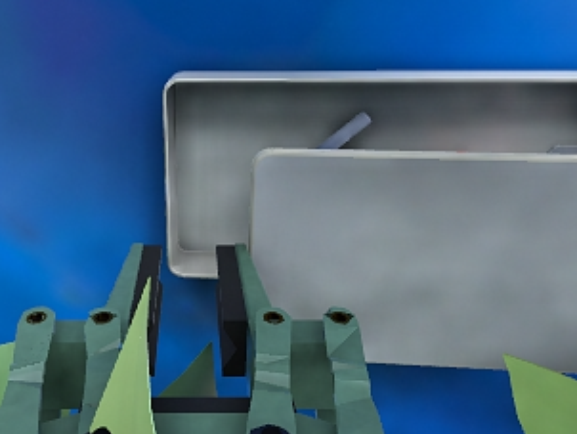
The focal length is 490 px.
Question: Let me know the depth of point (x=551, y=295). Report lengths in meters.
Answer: approx. 0.216 meters

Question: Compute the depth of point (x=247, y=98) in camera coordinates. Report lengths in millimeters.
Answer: approx. 212 millimeters

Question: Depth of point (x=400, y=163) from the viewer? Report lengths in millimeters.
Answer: approx. 187 millimeters

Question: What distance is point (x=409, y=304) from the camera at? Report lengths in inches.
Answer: approx. 8.3 inches

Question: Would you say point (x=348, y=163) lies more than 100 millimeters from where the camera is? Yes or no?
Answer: yes

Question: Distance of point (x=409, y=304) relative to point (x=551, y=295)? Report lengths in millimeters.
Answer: approx. 52 millimeters

